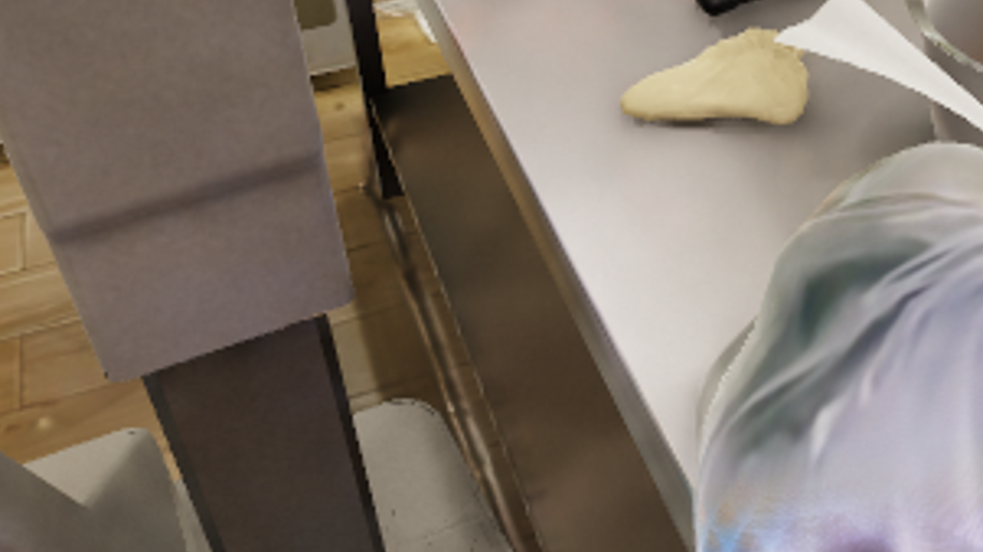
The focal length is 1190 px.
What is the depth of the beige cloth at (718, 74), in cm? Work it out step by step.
Real size ~ 9.1 cm
Edge pixels: (657, 73), (809, 77)
Size in the image = sqrt((809 - 657)**2 + (77 - 73)**2) = 152 px
Depth = focal length * real size / size in the image = 1190 * 9.1 / 152 = 71.2 cm
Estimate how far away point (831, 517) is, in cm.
35.5
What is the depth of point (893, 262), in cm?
38.5
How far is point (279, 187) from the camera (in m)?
0.679
